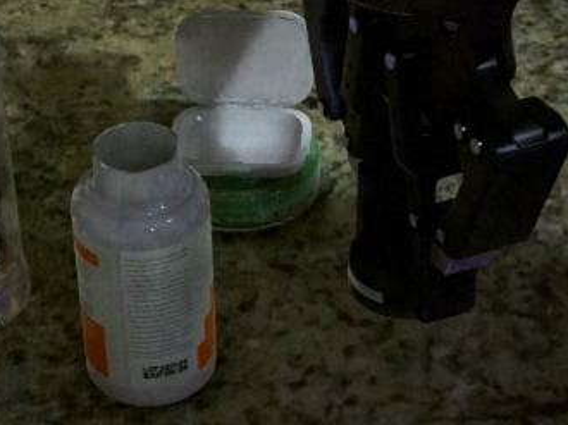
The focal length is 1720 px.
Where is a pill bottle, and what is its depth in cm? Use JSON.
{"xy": [154, 357], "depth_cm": 62.7}
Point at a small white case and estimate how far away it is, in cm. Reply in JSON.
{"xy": [245, 71], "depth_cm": 75.0}
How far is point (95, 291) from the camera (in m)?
0.619
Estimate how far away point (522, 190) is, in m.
0.518
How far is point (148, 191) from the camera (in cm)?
59.6
